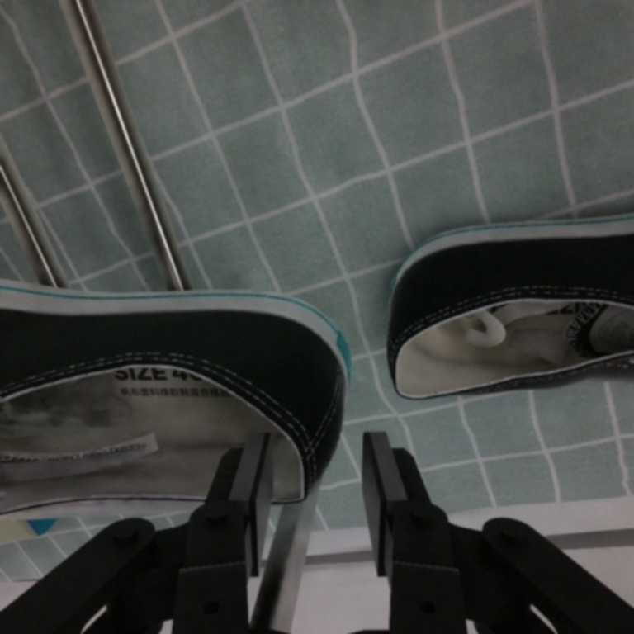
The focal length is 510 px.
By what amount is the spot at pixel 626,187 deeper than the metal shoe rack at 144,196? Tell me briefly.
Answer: About 1.4 in further away.
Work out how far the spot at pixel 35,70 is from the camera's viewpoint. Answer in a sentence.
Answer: It's about 10.3 in away.
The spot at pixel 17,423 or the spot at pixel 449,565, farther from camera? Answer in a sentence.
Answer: The farther one is the spot at pixel 17,423.
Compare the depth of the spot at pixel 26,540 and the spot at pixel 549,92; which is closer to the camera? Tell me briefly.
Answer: Going with the spot at pixel 549,92.
